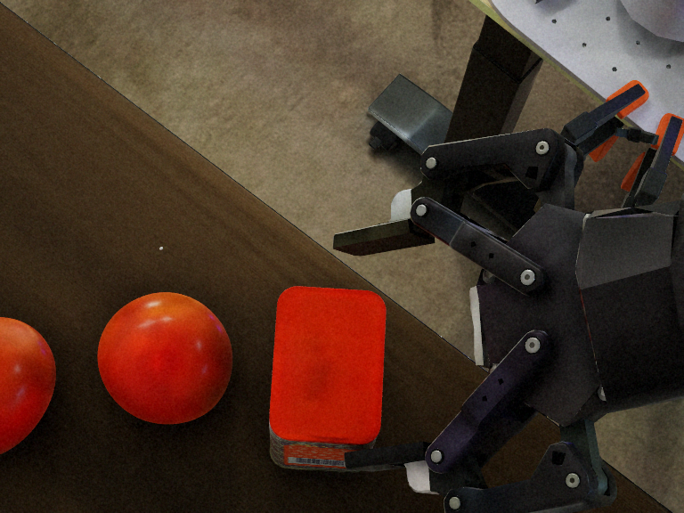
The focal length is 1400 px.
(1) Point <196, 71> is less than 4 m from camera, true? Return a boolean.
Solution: True
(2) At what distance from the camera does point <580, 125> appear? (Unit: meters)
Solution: 1.40
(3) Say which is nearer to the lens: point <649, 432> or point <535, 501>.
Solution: point <535, 501>
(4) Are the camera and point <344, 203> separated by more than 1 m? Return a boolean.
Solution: True
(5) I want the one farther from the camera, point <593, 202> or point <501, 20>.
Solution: point <593, 202>
